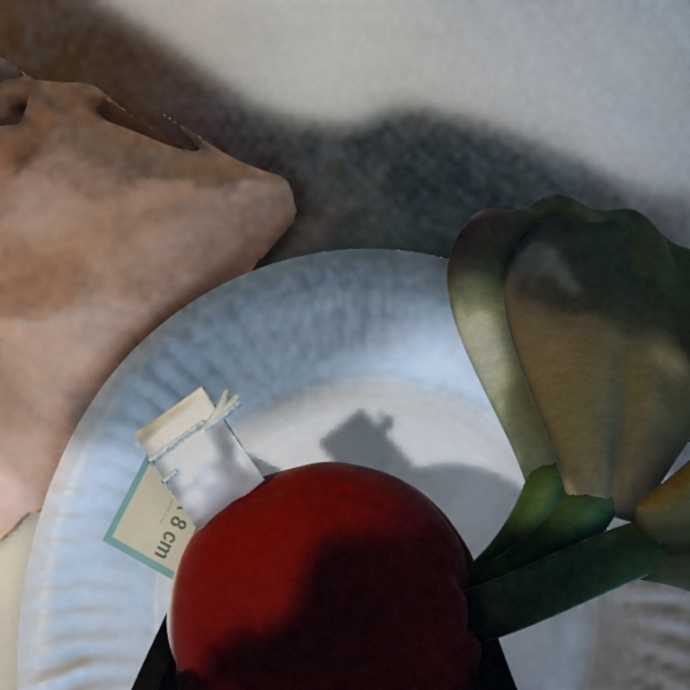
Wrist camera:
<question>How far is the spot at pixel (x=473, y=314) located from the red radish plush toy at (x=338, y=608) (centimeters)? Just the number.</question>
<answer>8.7</answer>
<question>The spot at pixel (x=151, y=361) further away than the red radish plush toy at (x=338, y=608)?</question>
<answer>yes</answer>
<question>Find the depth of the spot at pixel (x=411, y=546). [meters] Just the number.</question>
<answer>0.132</answer>
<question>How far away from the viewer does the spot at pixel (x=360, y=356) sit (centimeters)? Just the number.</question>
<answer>23.8</answer>
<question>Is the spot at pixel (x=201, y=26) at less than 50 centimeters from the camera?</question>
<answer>yes</answer>
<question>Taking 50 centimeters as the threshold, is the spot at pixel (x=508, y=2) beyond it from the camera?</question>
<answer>no</answer>
